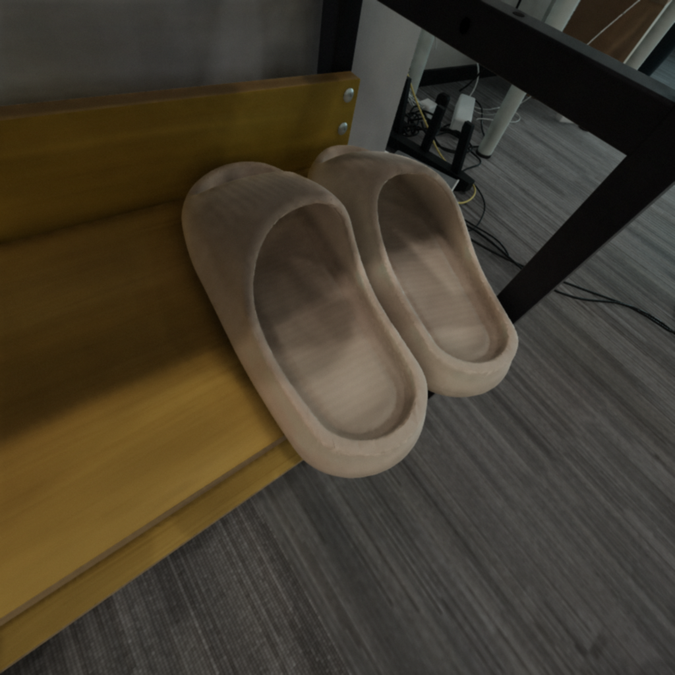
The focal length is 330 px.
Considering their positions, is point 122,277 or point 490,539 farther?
point 490,539

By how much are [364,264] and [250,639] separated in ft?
1.460

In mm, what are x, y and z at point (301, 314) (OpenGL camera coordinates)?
(-25, 16, -231)

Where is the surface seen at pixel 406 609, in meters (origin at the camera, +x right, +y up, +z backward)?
(0.089, -0.351, -0.422)

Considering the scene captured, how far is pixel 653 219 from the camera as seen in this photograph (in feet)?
3.527

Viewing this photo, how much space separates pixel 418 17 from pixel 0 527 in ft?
1.271

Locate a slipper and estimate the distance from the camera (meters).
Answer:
(267, 221), 0.200 meters

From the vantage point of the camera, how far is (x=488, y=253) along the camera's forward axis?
832mm

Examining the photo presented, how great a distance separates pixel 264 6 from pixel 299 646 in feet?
2.136

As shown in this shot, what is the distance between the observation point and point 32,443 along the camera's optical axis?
0.180 m

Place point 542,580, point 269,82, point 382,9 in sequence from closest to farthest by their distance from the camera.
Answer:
point 269,82 < point 382,9 < point 542,580

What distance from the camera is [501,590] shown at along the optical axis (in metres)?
0.451

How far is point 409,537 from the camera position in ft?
1.527

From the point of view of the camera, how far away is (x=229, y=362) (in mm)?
225

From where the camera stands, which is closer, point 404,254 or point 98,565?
point 404,254

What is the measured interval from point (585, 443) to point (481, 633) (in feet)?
1.205

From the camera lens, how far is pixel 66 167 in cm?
22.8

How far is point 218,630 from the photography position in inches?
15.00
